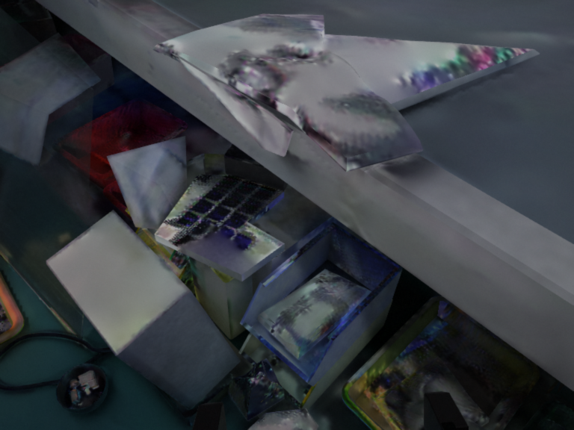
Taking 30 centimeters as the threshold, is the yellow parts tray @ (13, 317) beyond it from the camera? Return a boolean.
Answer: True
Taking 100 centimeters as the threshold, is the small round bowl @ (82, 384) beyond it from the camera? Return a boolean.
Answer: False
Taking 83 centimeters as the threshold, is the grey rectangular box @ (136, 284) beyond it from the camera? Return a boolean.
Answer: False
Taking 20 centimeters as the threshold, is the surface at (556, 210) beyond it from the camera? Return a boolean.
Answer: True
Taking 76 centimeters as the threshold, is the surface at (320, 375) beyond it from the camera? Return a boolean.
Answer: False
Taking 60 centimeters as the threshold, is the surface at (410, 106) beyond it from the camera? Return a boolean.
Answer: False
What's the camera depth reading for the surface at (481, 120)?
Answer: Roughly 32.9 centimeters.
What depth does the camera see the surface at (420, 257) at?
Answer: Roughly 29.1 centimeters.
